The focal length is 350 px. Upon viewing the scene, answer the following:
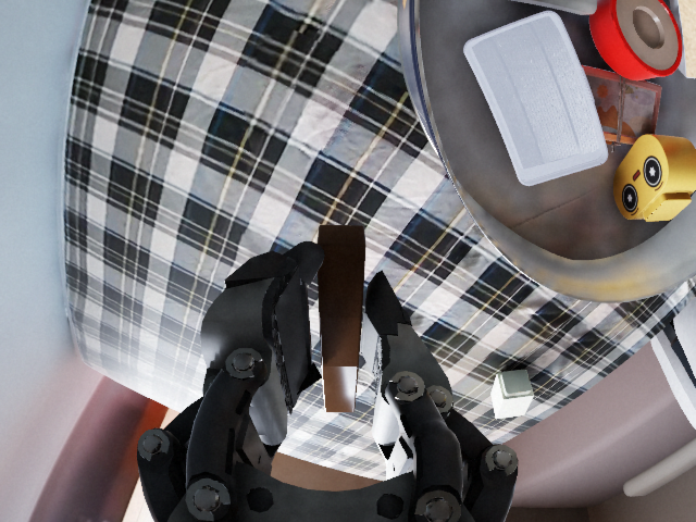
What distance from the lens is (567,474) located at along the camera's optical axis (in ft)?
3.802

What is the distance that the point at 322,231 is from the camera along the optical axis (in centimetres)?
10.6

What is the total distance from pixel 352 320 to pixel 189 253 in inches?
7.17

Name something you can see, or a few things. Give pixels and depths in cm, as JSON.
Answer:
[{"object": "small white box", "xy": [511, 401], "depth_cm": 27.1}, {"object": "yellow toy", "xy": [656, 195], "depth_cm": 13.3}, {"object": "brown comb", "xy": [334, 342], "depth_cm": 12.1}, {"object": "translucent ribbed box", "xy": [560, 128], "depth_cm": 13.4}]

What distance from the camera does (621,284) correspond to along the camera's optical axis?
16.6 centimetres

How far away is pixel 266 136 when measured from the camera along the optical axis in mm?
191

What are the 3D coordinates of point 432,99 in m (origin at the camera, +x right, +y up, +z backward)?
(0.044, 0.084, -0.163)

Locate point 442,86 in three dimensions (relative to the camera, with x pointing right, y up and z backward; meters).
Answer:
(0.049, 0.091, -0.160)

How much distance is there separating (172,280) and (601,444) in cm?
160.6

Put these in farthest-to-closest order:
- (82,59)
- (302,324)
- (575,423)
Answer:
(575,423) > (82,59) > (302,324)

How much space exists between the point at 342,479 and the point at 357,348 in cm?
147.9

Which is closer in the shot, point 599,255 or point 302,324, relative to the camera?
point 302,324

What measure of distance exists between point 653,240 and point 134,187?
379mm

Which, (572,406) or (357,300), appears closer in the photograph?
(357,300)

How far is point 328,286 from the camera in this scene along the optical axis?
0.354 ft

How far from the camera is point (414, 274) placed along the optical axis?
0.239m

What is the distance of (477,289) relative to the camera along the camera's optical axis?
0.241m

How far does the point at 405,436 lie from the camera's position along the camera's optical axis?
0.072 meters
